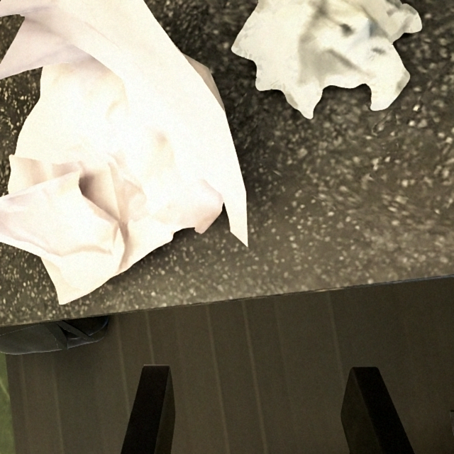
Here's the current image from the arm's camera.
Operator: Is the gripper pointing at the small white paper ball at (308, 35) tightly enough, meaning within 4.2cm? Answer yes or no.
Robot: no
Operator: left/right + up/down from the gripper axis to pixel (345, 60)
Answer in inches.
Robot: It's 1.6in to the right and 2.7in up in the gripper's frame.
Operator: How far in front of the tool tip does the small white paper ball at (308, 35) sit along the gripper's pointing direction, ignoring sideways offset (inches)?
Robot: Around 4.3in to go.
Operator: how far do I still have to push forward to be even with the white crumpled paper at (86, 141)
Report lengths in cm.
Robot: 13.4cm or so.
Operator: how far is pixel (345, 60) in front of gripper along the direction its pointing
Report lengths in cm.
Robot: Approx. 10.6cm.
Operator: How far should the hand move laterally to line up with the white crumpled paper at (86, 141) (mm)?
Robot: Just about 84mm to the left.
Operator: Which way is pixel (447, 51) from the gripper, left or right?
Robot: I'd say right.
